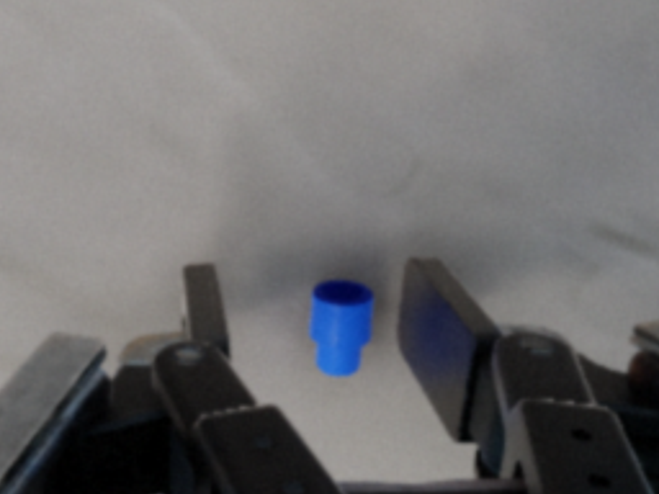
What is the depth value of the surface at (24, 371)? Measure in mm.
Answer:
107 mm.
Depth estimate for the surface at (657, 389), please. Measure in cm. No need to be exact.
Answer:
13 cm.
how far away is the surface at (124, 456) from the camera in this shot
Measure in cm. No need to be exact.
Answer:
12 cm.
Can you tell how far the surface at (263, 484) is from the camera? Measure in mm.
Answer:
90 mm.
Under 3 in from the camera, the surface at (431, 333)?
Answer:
No.
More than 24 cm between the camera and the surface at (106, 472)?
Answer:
No.
